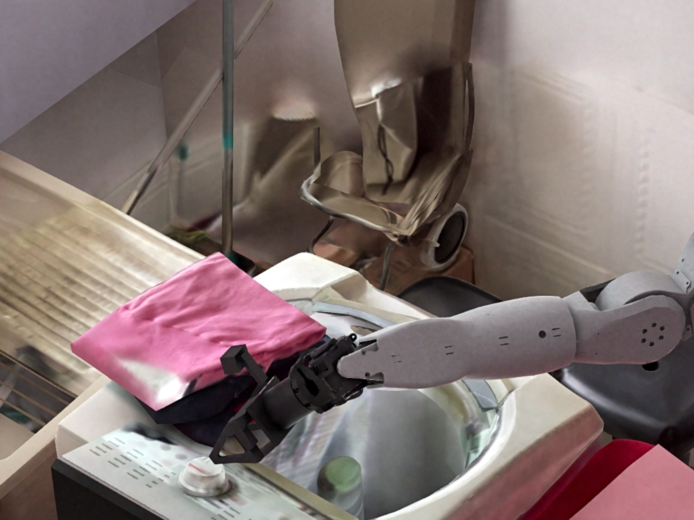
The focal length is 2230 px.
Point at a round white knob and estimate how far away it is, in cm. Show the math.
Position in the image: (214, 480)
Endpoints: (178, 477), (227, 477)
Size in pixels = 227 - 178 = 49 px
True size ≈ 6.8 cm
Depth = focal length * true size / size in pixels = 2230 * 6.8 / 49 = 309.5 cm
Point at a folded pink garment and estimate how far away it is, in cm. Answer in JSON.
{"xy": [227, 309], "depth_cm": 322.9}
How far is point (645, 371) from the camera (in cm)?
398.8
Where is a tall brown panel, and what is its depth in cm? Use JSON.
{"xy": [403, 52], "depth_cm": 404.6}
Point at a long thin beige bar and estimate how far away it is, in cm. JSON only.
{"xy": [204, 93], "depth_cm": 436.0}
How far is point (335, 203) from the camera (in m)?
4.27
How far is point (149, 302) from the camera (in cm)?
321.1
